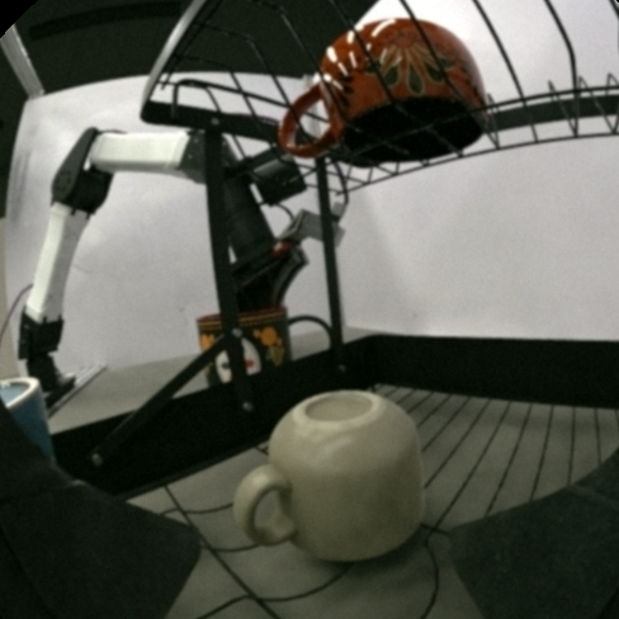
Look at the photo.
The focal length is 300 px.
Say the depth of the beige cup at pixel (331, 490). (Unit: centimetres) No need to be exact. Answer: 8
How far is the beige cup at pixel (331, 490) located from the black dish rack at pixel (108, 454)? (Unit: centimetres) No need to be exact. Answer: 13
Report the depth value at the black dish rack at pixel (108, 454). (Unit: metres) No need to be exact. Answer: 0.13
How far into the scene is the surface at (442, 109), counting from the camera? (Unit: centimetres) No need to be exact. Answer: 14
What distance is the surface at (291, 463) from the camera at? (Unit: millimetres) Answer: 94
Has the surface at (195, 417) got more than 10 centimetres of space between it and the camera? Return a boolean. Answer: true
